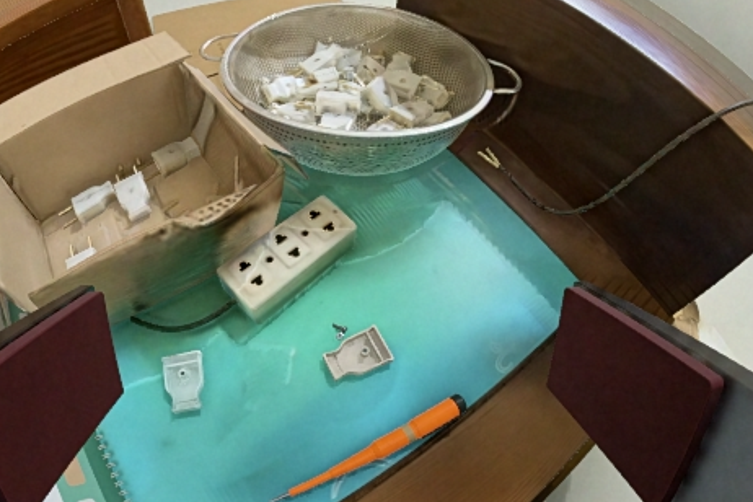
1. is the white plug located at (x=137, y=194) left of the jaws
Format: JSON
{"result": true}
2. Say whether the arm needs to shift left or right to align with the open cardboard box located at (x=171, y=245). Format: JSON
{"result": "left"}
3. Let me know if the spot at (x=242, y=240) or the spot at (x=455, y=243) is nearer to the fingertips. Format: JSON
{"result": "spot at (x=242, y=240)"}
